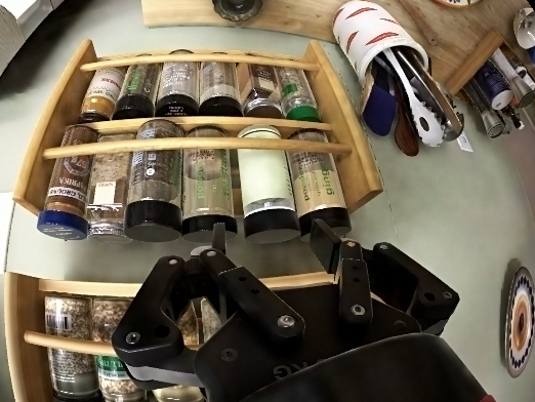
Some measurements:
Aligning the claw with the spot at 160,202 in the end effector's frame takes 7.8 centimeters to the left and 1.5 centimeters up.
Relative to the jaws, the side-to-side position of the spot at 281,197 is 1.9 centimeters to the right.
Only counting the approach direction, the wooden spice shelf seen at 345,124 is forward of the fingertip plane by 7.7 centimeters.
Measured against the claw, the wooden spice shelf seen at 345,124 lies right.
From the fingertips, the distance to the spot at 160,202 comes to 8.3 centimeters.
